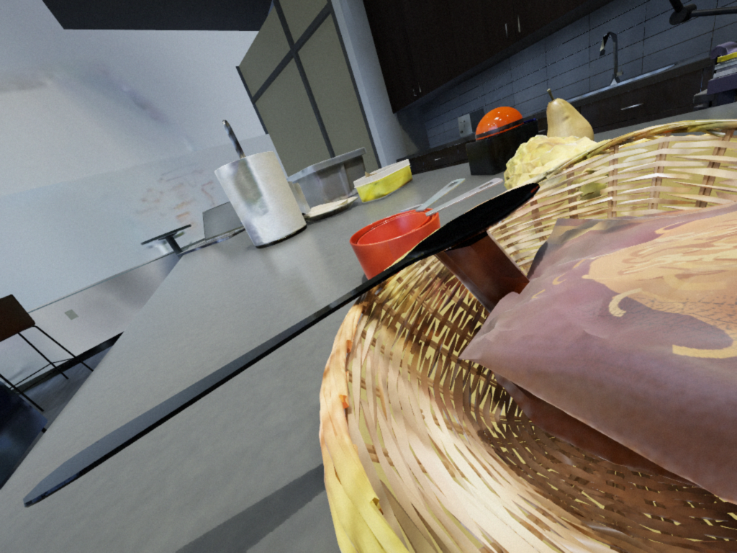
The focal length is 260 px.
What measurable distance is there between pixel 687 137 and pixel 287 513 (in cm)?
25.8

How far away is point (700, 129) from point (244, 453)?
11.16 inches

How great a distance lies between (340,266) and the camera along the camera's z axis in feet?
1.18

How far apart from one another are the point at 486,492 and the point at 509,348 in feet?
0.12

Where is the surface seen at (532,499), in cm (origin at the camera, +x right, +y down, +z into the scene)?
(4.3, 5.8, 6.9)

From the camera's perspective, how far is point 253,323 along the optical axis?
11.23 inches

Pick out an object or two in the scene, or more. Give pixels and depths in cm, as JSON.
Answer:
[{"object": "spoon", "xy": [435, 244], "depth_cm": 11.8}, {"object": "paper towel roll", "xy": [263, 203], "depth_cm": 65.3}, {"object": "measuring cup", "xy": [460, 181], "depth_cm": 29.8}]

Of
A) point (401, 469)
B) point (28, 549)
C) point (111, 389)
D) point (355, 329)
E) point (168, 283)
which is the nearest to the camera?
point (401, 469)

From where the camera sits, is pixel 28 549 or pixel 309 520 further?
pixel 28 549

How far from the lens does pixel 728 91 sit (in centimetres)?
51.5

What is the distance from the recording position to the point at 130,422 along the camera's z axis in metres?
0.09

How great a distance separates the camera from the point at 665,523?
66 millimetres

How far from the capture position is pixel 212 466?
0.14 m

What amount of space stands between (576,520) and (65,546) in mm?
218

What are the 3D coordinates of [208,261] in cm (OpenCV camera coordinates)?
(-52.4, -5.1, 85.8)

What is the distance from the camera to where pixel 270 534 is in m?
0.10

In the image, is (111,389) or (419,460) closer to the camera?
(419,460)

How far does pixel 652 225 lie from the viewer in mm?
81
